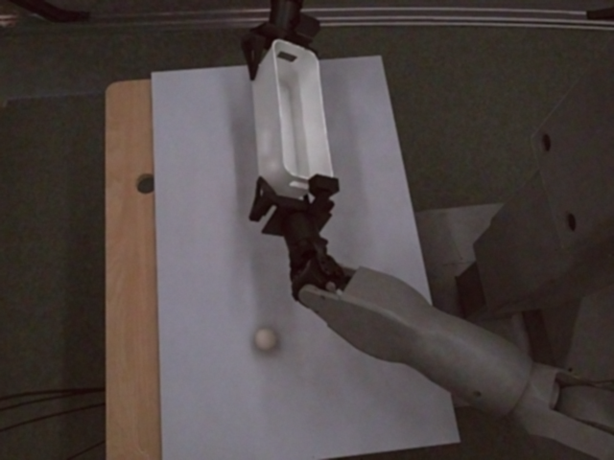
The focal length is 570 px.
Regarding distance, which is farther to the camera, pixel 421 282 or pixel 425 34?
pixel 425 34

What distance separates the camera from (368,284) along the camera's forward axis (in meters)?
0.83

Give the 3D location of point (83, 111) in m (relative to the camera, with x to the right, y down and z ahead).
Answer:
(-0.735, -0.391, 1.871)

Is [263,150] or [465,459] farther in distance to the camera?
[465,459]

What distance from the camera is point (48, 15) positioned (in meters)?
1.93

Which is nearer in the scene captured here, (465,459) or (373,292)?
(373,292)

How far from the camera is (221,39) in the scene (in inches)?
78.57

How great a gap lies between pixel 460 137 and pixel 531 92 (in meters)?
0.32

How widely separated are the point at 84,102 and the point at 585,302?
1.60m

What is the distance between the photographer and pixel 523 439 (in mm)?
1558

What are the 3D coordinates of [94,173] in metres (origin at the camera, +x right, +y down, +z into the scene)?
(-0.671, -0.177, 1.792)

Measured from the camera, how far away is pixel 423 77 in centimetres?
197.3

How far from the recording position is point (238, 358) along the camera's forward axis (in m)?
1.00

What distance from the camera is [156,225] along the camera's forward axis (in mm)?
1085

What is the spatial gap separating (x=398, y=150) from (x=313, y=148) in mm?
238

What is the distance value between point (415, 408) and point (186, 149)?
2.171 ft

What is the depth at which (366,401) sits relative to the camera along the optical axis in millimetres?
985
